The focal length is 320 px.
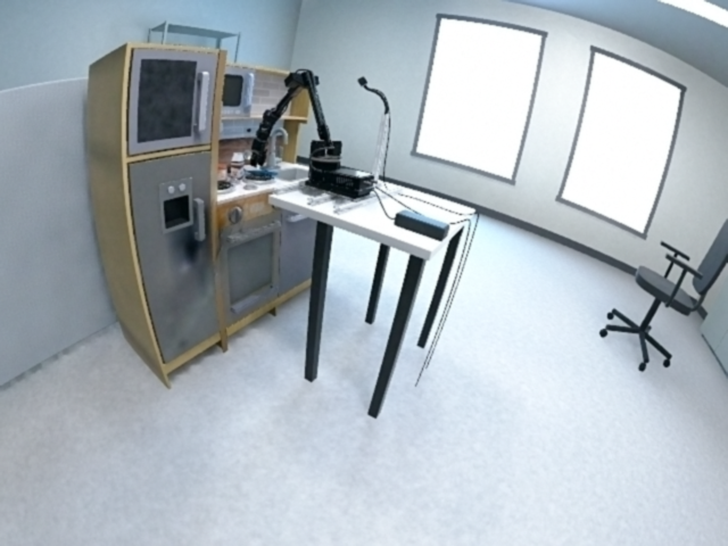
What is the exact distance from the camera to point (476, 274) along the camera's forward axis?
2.158 metres

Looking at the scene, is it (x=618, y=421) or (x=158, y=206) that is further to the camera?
(x=618, y=421)

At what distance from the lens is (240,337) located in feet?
4.100

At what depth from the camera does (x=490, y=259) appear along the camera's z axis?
8.059 ft

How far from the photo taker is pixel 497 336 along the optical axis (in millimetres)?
1543

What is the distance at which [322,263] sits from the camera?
0.881 metres

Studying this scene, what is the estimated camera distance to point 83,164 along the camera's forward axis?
763 millimetres

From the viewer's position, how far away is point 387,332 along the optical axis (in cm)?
144.7

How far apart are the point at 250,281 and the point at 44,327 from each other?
0.894 m

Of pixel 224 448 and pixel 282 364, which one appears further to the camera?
pixel 282 364

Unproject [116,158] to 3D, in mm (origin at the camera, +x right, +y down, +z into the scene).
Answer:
(-603, -279, 582)

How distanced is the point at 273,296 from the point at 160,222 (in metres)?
0.659

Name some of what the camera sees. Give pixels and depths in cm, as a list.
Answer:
- gray fridge door (174,225): 78.0 cm
- freezer door (173,80): 58.7 cm
- oven door (238,245): 105.2 cm

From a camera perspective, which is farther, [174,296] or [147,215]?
[174,296]

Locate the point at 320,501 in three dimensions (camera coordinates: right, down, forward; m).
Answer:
(-0.120, 0.627, 0.720)

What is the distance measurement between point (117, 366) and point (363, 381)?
969 millimetres

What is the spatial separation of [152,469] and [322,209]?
0.901m

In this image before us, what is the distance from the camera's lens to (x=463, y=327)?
1575 millimetres
